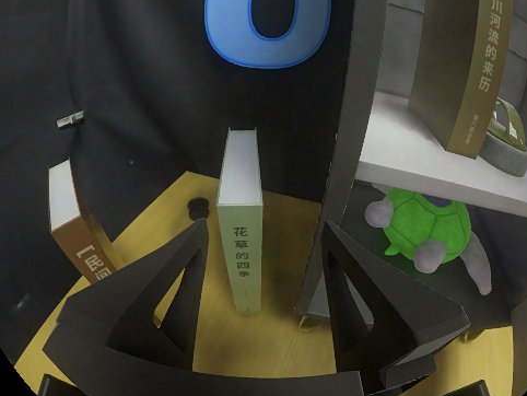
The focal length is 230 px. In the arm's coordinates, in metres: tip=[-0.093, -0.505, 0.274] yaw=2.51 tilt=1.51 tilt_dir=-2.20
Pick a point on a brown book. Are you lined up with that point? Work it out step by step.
Brown book: pixel (68, 229)
Spot straight below the gripper: (263, 355)
Offset right in the picture ≈ -0.193 m
Offset up in the picture ≈ 0.024 m
Picture right, in the arm's axes = (cos(yaw), sin(yaw)) = (cos(2.51), sin(2.51)) = (-0.807, 0.590)
Picture up, in the arm's axes = (-sin(yaw), cos(yaw)) = (-0.590, -0.807)
Move = offset right · picture right + offset up · picture up = -0.193 · (-0.807, 0.590) + 0.024 · (-0.590, -0.807) = (0.142, -0.133) m
Goal = tip + move = (-0.093, -0.505) + (0.142, -0.133) = (0.049, -0.638) m
Length of the move = √(0.142² + (-0.133)²) = 0.195 m
Lined up (within 0.02 m)? 0.195 ≥ 0.02, so no
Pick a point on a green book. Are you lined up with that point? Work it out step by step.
Green book: pixel (236, 240)
Spot straight below the gripper: (263, 355)
Offset right in the picture ≈ -0.028 m
Offset up in the picture ≈ 0.072 m
Picture right, in the arm's axes = (cos(yaw), sin(yaw)) = (cos(2.51), sin(2.51)) = (-0.807, 0.590)
Picture up, in the arm's axes = (-sin(yaw), cos(yaw)) = (-0.590, -0.807)
Move = offset right · picture right + offset up · picture up = -0.028 · (-0.807, 0.590) + 0.072 · (-0.590, -0.807) = (-0.020, -0.075) m
Goal = tip + move = (-0.093, -0.505) + (-0.020, -0.075) = (-0.113, -0.580) m
Length of the move = √((-0.020)² + (-0.075)²) = 0.078 m
Lined up (within 0.02 m)? 0.078 ≥ 0.02, so no
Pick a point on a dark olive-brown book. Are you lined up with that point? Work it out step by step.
Dark olive-brown book: pixel (473, 21)
Spot straight below the gripper: (263, 355)
Offset right in the picture ≈ 0.162 m
Offset up in the picture ≈ 0.079 m
Picture right, in the arm's axes = (cos(yaw), sin(yaw)) = (cos(2.51), sin(2.51)) = (-0.807, 0.590)
Picture up, in the arm's axes = (-sin(yaw), cos(yaw)) = (-0.590, -0.807)
Move = offset right · picture right + offset up · picture up = 0.162 · (-0.807, 0.590) + 0.079 · (-0.590, -0.807) = (-0.177, 0.032) m
Goal = tip + move = (-0.093, -0.505) + (-0.177, 0.032) = (-0.270, -0.473) m
Length of the move = √((-0.177)² + 0.032²) = 0.180 m
Lined up (within 0.02 m)? 0.180 ≥ 0.02, so no
